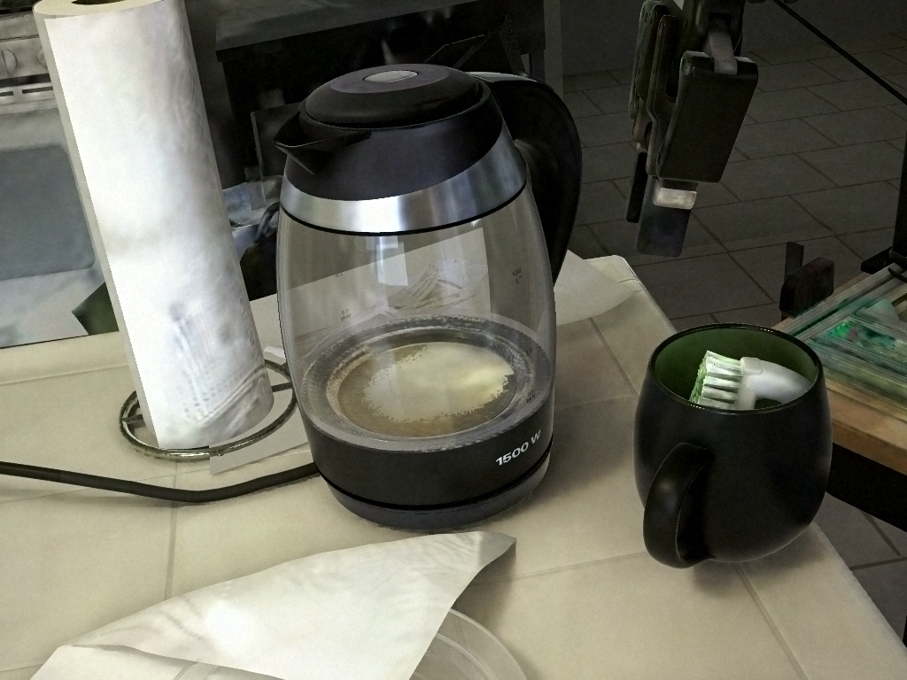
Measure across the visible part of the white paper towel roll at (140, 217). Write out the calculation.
True size ≈ 8.4 cm
Edges: (91, 231), (224, 196)
Apparent size = √((224 − 91)² + (231 − 196)²) = 138 px
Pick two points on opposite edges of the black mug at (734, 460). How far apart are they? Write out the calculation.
True size ≈ 12.8 cm
Edges: (718, 323), (746, 561)
Apparent size = √((746 − 718)² + (561 − 323)²) = 240 px
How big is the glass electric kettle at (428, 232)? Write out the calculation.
True size ≈ 24.4 cm
Edges: (424, 63), (437, 510)
Apparent size = √((437 − 424)² + (510 − 63)²) = 447 px
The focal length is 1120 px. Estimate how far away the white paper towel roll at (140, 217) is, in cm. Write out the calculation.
Distance from the camera = focal length × true size / apparent size = 1120 × 8.4 / 138 = 68.2 cm
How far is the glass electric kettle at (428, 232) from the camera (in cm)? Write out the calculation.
Distance from the camera = focal length × true size / apparent size = 1120 × 24.4 / 447 = 61.1 cm
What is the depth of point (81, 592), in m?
0.629
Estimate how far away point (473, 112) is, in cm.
56.6
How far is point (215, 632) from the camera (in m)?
0.552
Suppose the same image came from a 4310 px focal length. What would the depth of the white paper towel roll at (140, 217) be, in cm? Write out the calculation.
Distance from the camera = focal length × true size / apparent size = 4310 × 8.4 / 138 = 262.3 cm
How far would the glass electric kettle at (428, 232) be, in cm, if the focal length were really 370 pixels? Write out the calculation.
Distance from the camera = focal length × true size / apparent size = 370 × 24.4 / 447 = 20.2 cm
